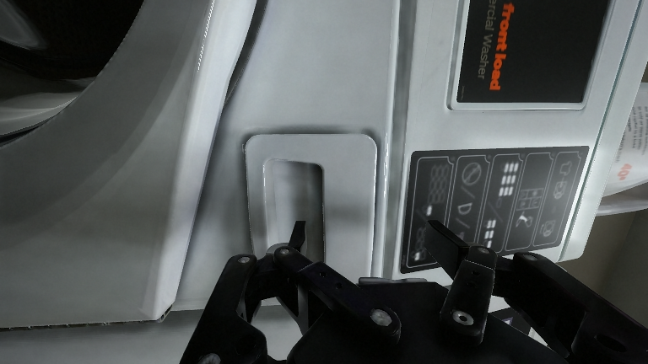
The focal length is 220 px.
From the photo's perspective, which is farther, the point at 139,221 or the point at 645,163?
the point at 645,163

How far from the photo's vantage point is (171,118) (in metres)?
0.113

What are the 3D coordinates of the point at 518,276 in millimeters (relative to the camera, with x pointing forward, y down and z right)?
(103, 45, 91)

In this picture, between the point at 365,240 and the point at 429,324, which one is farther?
the point at 365,240

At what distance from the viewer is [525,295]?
104 millimetres

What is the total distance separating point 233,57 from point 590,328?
197 millimetres

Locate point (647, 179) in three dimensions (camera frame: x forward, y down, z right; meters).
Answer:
(0.277, -0.004, 0.409)

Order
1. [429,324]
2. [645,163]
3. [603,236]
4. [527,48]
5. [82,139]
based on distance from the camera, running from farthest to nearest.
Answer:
[603,236]
[645,163]
[527,48]
[82,139]
[429,324]

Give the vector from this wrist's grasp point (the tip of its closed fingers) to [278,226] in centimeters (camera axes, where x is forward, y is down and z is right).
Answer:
(0.3, 0.2, -6.6)

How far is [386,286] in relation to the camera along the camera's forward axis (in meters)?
0.091

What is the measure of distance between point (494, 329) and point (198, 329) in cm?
9.6

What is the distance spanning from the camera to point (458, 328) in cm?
6.5

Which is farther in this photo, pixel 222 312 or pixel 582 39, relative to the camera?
pixel 582 39

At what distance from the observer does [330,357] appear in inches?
2.47

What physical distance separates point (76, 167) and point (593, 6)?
1.230 feet

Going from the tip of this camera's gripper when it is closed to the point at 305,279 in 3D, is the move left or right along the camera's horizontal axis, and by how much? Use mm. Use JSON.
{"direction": "left", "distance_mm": 37}

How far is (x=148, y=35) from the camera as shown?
106mm

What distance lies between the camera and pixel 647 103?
0.261 meters

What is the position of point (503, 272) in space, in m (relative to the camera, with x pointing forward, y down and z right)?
(0.105, 0.043, 0.086)

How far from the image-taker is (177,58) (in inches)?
4.20

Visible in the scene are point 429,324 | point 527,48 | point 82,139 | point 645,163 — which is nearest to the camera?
point 429,324

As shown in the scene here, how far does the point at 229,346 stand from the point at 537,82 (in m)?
0.264

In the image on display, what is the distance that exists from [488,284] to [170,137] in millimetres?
159

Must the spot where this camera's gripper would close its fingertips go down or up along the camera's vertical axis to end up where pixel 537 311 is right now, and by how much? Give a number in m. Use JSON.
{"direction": "down", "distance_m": 0.027}

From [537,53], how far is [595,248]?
1.800 m

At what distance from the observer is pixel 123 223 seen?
128 millimetres

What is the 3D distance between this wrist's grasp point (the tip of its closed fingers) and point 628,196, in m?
0.468
